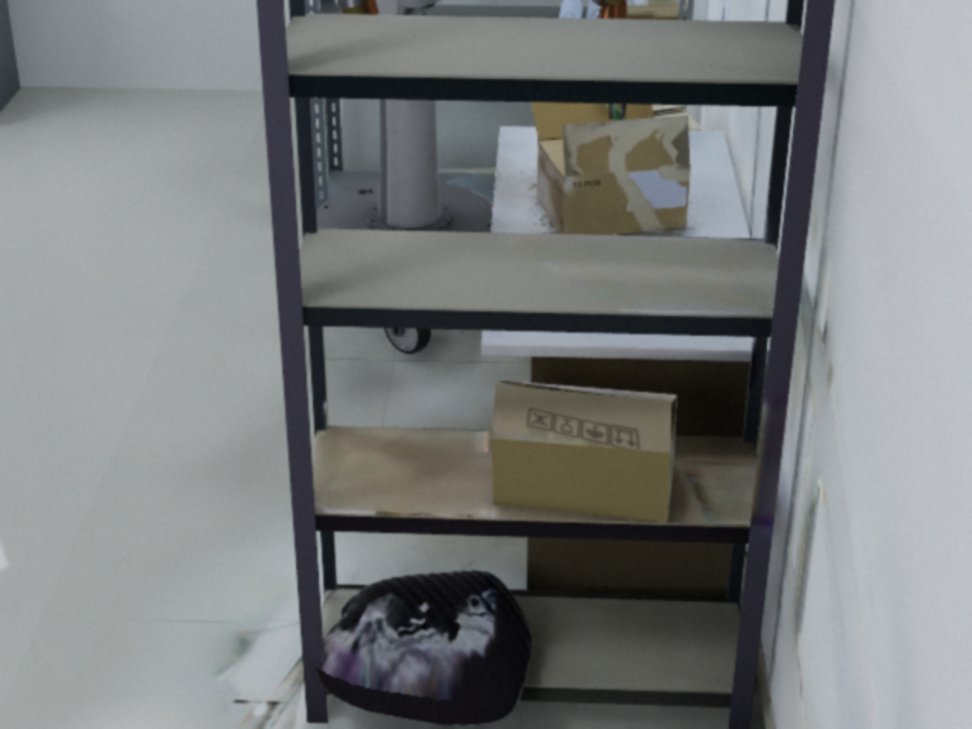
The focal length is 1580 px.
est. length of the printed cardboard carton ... 1 foot
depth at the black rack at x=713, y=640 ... 11 feet
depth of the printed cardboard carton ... 10 feet
